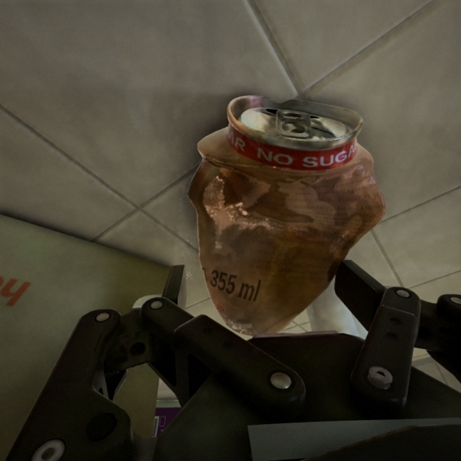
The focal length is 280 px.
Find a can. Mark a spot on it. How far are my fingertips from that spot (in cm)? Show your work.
Where the fingertips would meet: at (257, 268), depth ≈ 16.9 cm
Can: at (263, 170), depth ≈ 10.1 cm
Forward = object depth - fingertip depth = 10.1 - 16.9 = -6.8 cm
Right of the fingertips ≈ -0.4 cm
Down from the fingertips ≈ -4.5 cm
Distance = √(forward² + right² + down²) = √((-6.8)² + (-0.4)² + (-4.5)²) = 8.2 cm
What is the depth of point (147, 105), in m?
0.127
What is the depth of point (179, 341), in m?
0.087
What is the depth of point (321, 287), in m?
0.164
